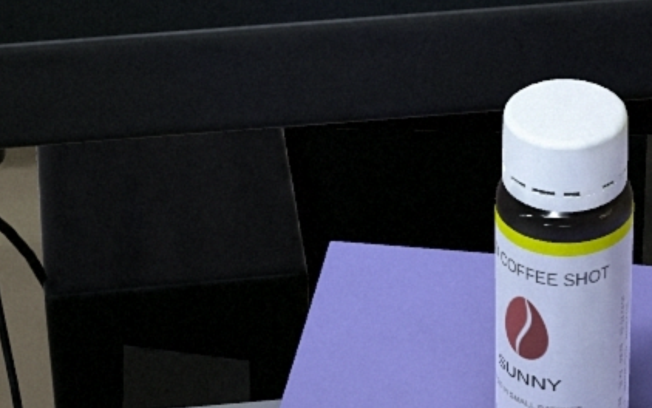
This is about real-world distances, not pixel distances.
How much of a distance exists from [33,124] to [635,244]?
45.7 centimetres

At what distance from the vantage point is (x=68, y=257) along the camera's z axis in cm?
104.4

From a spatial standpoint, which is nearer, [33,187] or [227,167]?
[227,167]

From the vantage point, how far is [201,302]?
1034mm

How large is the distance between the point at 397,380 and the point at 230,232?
1.523 ft

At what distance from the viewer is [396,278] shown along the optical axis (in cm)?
61.7

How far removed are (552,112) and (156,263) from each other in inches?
20.71

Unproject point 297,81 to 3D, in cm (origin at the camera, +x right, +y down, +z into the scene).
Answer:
(-0.6, -2.5, 63.4)

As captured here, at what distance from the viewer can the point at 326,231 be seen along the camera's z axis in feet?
3.503

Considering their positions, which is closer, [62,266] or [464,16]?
[464,16]

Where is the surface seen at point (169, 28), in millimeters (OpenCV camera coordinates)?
(-31, -35, 624)

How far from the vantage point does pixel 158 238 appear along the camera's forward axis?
1.051 metres

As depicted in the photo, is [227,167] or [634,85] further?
[227,167]

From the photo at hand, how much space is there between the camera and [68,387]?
1048 mm

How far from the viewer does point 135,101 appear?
2.075 ft

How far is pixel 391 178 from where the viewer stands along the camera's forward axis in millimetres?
1092

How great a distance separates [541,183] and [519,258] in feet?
0.055
